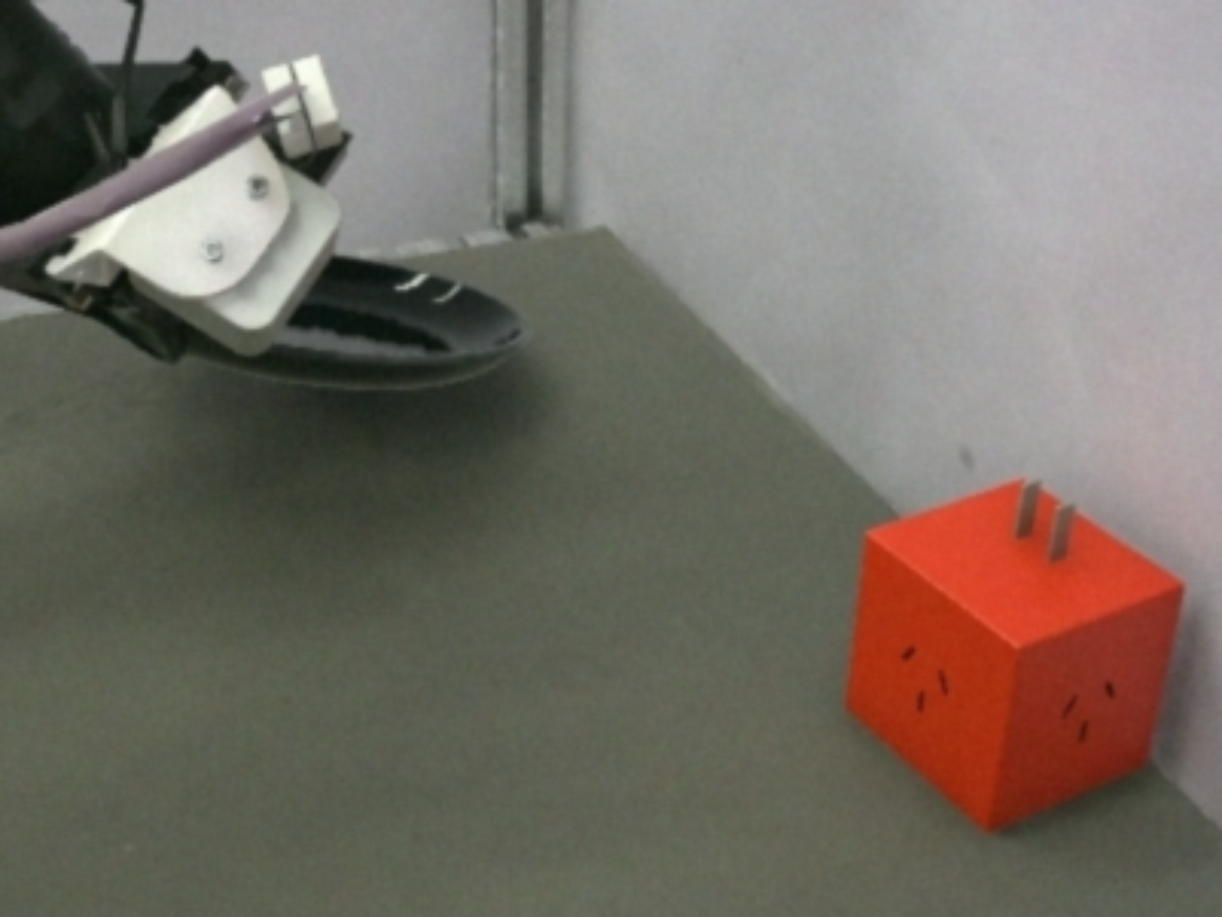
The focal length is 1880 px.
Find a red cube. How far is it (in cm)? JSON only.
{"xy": [1001, 690], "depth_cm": 47.1}
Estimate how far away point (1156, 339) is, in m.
0.493
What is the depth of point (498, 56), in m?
0.848
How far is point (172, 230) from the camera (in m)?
0.451
